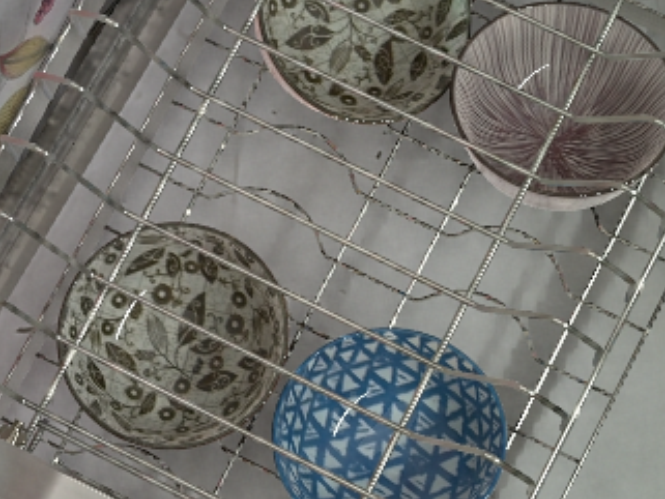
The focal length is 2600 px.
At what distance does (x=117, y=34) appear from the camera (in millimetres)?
1432

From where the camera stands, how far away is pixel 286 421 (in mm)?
1281

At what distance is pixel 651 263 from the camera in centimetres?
101.4

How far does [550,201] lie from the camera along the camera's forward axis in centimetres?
128.0

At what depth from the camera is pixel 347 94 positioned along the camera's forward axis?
1340mm

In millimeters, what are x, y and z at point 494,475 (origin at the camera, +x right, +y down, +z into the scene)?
(79, 110, 1261)

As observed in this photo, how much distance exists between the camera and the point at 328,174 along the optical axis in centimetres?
139.7

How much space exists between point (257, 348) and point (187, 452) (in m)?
0.09

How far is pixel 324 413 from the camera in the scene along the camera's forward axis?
1.31 m

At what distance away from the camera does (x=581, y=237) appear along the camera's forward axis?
138.3cm

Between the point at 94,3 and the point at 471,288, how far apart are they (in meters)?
0.19

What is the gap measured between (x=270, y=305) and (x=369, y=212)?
12.1 centimetres

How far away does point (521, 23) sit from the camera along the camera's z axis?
1.33 metres

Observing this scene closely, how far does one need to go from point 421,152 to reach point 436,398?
154 mm

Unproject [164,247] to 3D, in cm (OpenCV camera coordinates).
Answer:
(-8.5, -0.1, 130.9)

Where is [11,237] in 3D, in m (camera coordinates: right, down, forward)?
(-0.176, -0.007, 1.421)

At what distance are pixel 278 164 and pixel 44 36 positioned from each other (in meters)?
0.15

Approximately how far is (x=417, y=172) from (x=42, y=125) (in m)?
0.23
